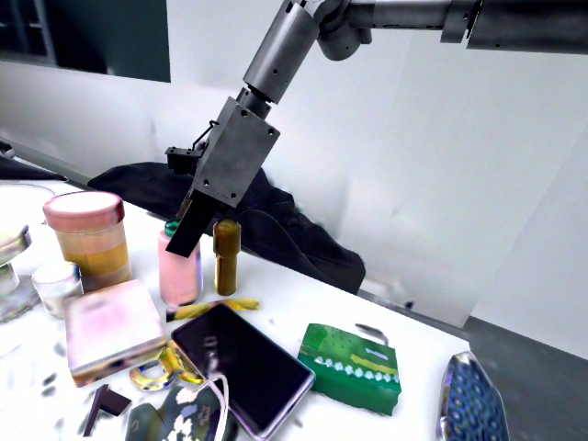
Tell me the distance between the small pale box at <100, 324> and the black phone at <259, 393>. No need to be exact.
7 in or so.
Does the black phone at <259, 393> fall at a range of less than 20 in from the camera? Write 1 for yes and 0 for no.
1
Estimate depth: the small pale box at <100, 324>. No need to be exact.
It's about 11 in away.
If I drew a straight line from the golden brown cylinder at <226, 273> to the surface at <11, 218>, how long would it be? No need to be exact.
Roughly 10 in.
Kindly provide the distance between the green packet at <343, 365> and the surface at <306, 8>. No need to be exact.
Best guess: 14 in.
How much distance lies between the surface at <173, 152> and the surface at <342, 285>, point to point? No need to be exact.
Close to 42 in.
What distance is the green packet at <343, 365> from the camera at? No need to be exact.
Looks like 11 in.
